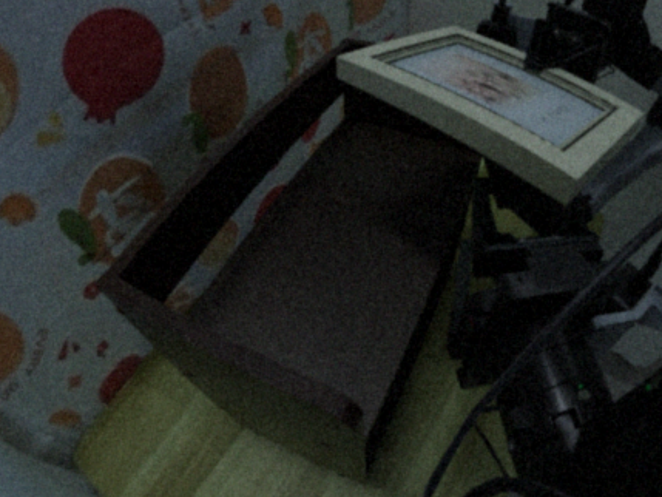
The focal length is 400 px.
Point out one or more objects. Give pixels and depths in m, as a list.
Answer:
- dark brown wooden shelf (349, 270): 0.388 m

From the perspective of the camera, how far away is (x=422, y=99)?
0.770ft

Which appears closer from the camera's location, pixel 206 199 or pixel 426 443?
pixel 206 199

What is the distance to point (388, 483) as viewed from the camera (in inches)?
18.83

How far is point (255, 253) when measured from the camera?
410mm

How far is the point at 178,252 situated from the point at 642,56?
0.51m

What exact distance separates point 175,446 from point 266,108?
492 mm

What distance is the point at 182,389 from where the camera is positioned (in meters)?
0.58

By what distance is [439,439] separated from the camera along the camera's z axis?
0.51 m

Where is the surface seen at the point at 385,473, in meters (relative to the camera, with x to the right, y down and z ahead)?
(0.069, 0.309, 0.488)

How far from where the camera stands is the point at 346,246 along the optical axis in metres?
0.41

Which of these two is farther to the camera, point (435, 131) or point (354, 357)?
point (435, 131)

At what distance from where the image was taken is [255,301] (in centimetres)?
37.4

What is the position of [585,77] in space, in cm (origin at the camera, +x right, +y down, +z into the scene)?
(23.1, -16.3, 29.5)

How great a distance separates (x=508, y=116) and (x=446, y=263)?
47.4 cm

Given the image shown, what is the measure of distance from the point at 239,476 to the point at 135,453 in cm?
18.0

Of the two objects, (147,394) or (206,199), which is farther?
(147,394)

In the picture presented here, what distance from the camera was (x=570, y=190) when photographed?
7.05 inches
